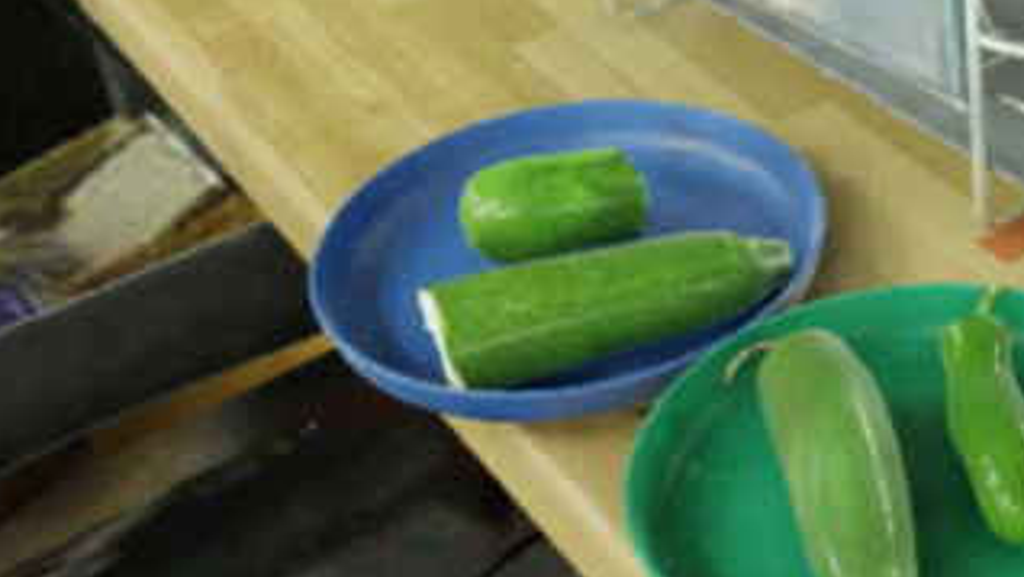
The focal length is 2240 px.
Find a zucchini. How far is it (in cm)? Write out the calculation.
Location: (561, 291)
Edge pixels: (438, 343), (792, 255)
Size in pixels = sqrt((792 - 438)^2 + (343 - 255)^2) = 365 px
Actual size: about 13.0 cm
Depth = focal length * actual size / size in pixels = 2240 * 13.0 / 365 = 79.8 cm
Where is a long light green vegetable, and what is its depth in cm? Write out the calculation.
Location: (835, 475)
Edge pixels: (792, 505), (901, 454)
Size in pixels = sqrt((901 - 792)^2 + (505 - 454)^2) = 120 px
Actual size: about 3.7 cm
Depth = focal length * actual size / size in pixels = 2240 * 3.7 / 120 = 69.1 cm
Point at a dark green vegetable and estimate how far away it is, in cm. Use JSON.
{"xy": [993, 414], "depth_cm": 69.4}
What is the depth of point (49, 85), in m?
1.650
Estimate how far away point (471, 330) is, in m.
0.742
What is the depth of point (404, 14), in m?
1.012
